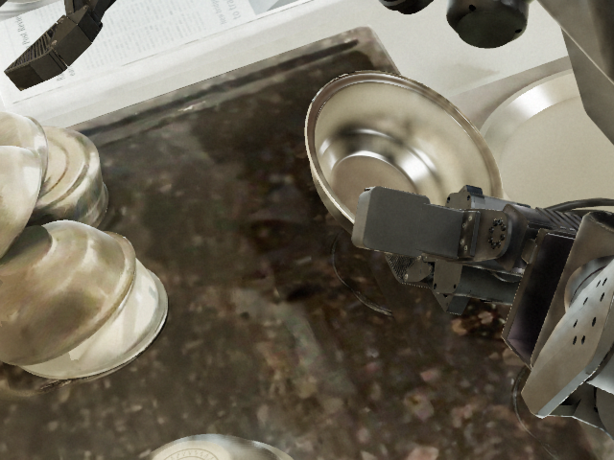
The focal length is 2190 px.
distance the small round steel bowl located at (6, 194) and the dull brownish metal bowl located at (32, 324)
(Unit: metres)
Answer: 0.12 m
What depth would a depth sensor at the camera report for the small round steel bowl located at (6, 194)? (Unit: metres)
Answer: 1.92 m
closest to cam between the surface at (387, 126) and the surface at (451, 229)?
Answer: The surface at (451, 229)
Estimate depth: the dull brownish metal bowl located at (32, 324). (Unit: metres)
Answer: 1.91 m
